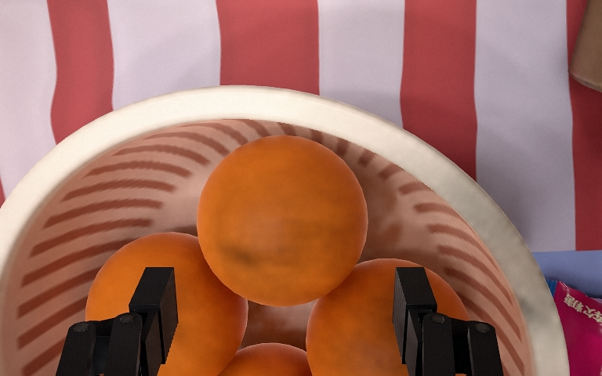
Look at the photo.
**Determine whether the point at (x=370, y=117) is positioned farther from the camera than the orange at (x=268, y=246).**
Nope

**Compute the depth of the point at (x=299, y=359) in camera coordinates. Say it as you would aloud.**
Ten inches

**camera to the point at (x=457, y=301) distance pls
Say it as you would aloud.**
Nine inches

**Looking at this photo, what's the depth of the point at (x=582, y=339)? Say it as you would aloud.**
Ten inches

